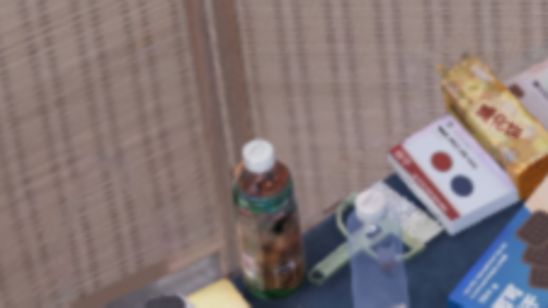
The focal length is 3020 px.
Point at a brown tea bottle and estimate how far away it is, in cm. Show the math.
Pixel: (272, 248)
Opposite edges: (237, 233), (300, 224)
Size in the image = √((300 − 237)² + (233 − 224)²) = 64 px
Actual size ≈ 6.4 cm
Distance from the camera = focal length × actual size / size in the image = 3020 × 6.4 / 64 = 302.0 cm
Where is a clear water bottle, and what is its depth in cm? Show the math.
Pixel: (372, 243)
Opposite edges: (349, 261), (402, 256)
Size in the image = √((402 − 349)² + (261 − 256)²) = 53 px
Actual size ≈ 5.3 cm
Distance from the camera = focal length × actual size / size in the image = 3020 × 5.3 / 53 = 302.0 cm
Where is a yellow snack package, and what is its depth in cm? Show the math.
Pixel: (507, 132)
Opposite edges: (475, 138), (518, 101)
Size in the image = √((518 − 475)² + (138 − 101)²) = 57 px
Actual size ≈ 6.1 cm
Distance from the camera = focal length × actual size / size in the image = 3020 × 6.1 / 57 = 323.2 cm
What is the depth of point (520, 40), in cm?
385.0
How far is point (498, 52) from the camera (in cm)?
386.7
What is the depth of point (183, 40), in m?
3.83
